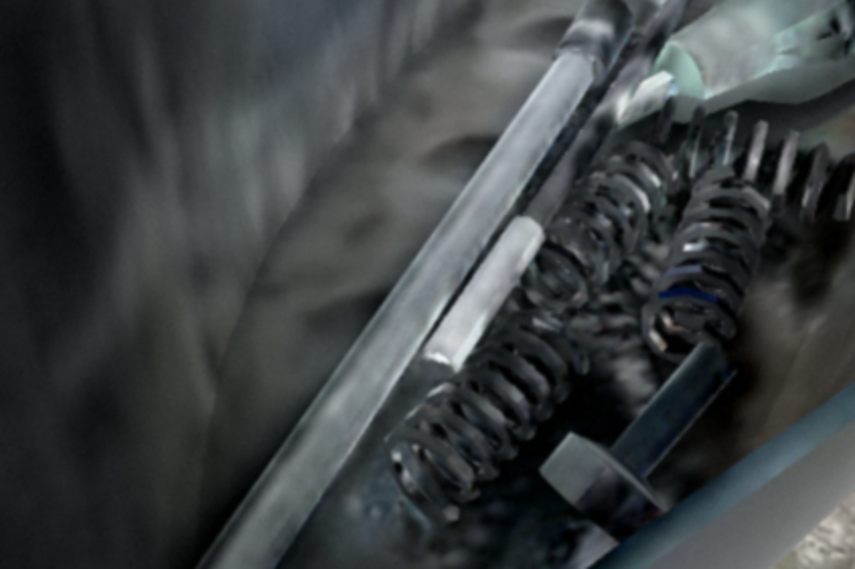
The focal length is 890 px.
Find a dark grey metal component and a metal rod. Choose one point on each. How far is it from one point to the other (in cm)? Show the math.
Dark grey metal component: at (600, 489), depth ≈ 13.1 cm
Metal rod: at (485, 296), depth ≈ 15.0 cm
Difference in the image plane ≈ 3.5 cm
Depth difference = 15.0 − 13.1 = 1.9 cm
Total distance = √(difference in the image plane² + depth difference²) = √(3.5² + 1.9²) = 4.0 cm
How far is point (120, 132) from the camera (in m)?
0.129
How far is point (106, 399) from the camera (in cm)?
12.4
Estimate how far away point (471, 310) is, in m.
0.148
